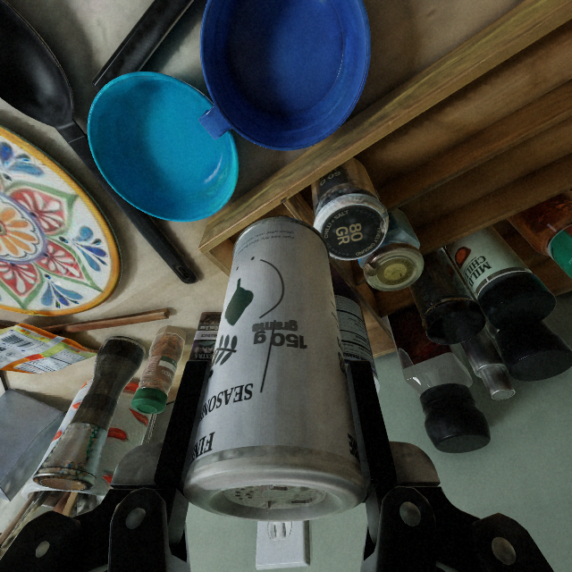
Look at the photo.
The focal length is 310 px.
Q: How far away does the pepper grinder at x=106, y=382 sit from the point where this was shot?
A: That's 17.0 inches.
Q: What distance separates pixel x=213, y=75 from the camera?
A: Depth: 8.5 inches.
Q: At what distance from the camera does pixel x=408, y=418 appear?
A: Approximately 13.9 inches.
